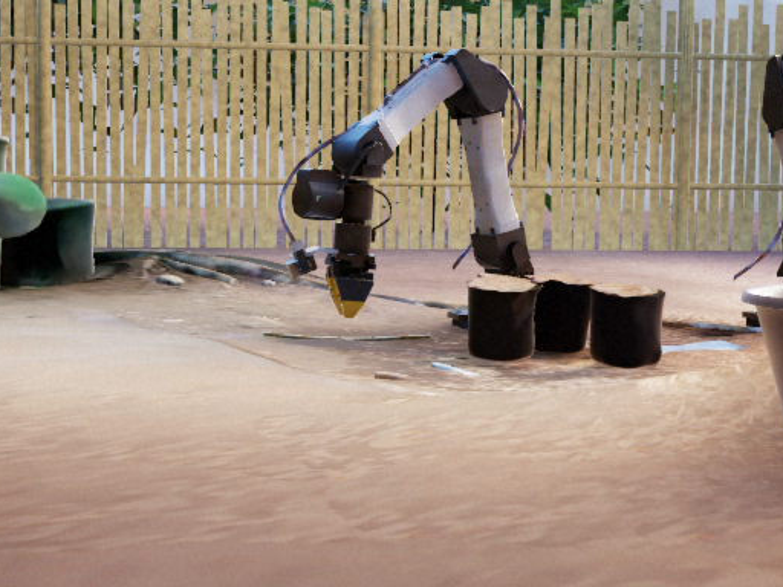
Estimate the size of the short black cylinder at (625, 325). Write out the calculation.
Physical span ≈ 11.2 cm
Edge pixels: (622, 368), (628, 284)
Span in pixels = √((628 - 622)² + (368 - 284)²) = 84 px
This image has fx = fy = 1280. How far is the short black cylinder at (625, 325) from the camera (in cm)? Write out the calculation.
Distance = focal length × physical span / span in pixels = 1280 × 11.2 / 84 = 170.7 cm
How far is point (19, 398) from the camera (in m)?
1.307
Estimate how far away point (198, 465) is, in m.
1.015
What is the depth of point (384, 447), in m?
1.090
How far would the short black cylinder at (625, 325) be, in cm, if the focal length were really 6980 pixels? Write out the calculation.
Distance = focal length × physical span / span in pixels = 6980 × 11.2 / 84 = 930.7 cm
